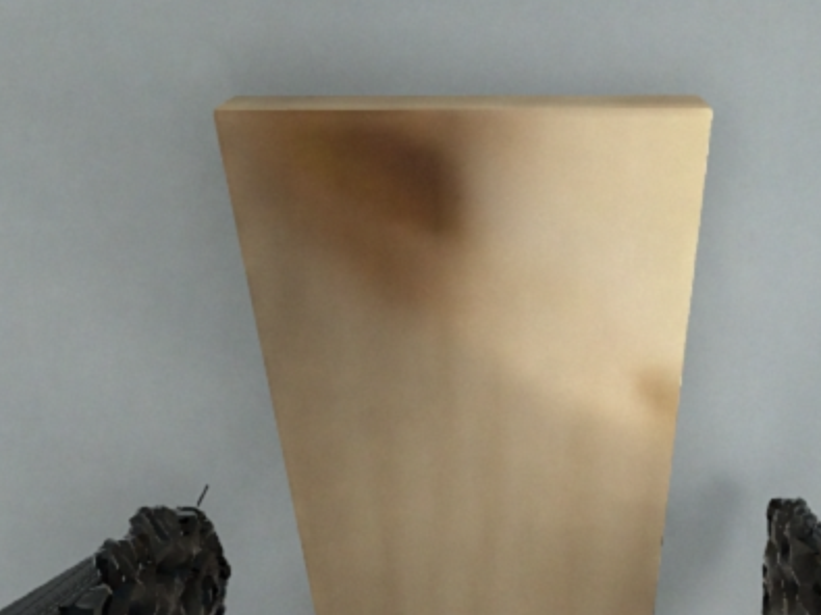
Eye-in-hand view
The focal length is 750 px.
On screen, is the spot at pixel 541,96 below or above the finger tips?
Above.
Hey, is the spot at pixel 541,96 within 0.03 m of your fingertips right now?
No.
